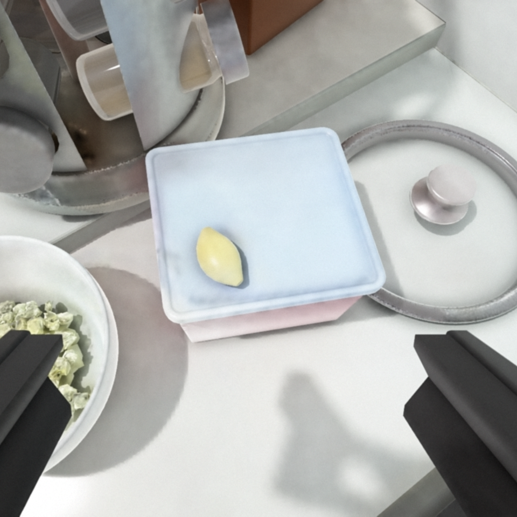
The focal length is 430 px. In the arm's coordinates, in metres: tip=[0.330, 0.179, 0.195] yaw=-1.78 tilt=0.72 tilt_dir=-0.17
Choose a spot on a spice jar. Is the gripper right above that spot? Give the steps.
Spice jar: pixel (215, 52)
Going straight down, the gripper lands at: (233, 402)
Offset right in the picture ≈ -0.009 m
Offset up in the picture ≈ 0.178 m
Picture right, in the arm's axes = (cos(yaw), sin(yaw)) = (cos(-1.78), sin(-1.78)) = (-0.208, -0.978)
Picture up, in the arm's axes = (-sin(yaw), cos(yaw)) = (0.978, -0.208)
Move = offset right × picture right + offset up × picture up = -0.009 × (-0.208, -0.978) + 0.178 × (0.978, -0.208) = (0.176, -0.028) m
Goal = tip + move = (0.330, 0.179) + (0.176, -0.028) = (0.506, 0.151) m
Distance to move = √(0.176² + (-0.028)²) = 0.178 m
Lined up (within 0.02 m)? 0.178 ≥ 0.02, so no
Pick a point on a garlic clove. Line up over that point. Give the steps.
Garlic clove: pixel (223, 270)
Going straight down, the gripper lands at: (233, 402)
Offset right in the picture ≈ -0.005 m
Offset up in the picture ≈ 0.050 m
Picture right, in the arm's axes = (cos(yaw), sin(yaw)) = (cos(-1.78), sin(-1.78)) = (-0.208, -0.978)
Picture up, in the arm's axes = (-sin(yaw), cos(yaw)) = (0.978, -0.208)
Move = offset right × picture right + offset up × picture up = -0.005 × (-0.208, -0.978) + 0.050 × (0.978, -0.208) = (0.050, -0.006) m
Goal = tip + move = (0.330, 0.179) + (0.050, -0.006) = (0.380, 0.173) m
Distance to move = √(0.050² + (-0.006)²) = 0.050 m
Already lined up (within 0.02 m)? 0.050 ≥ 0.02, so no
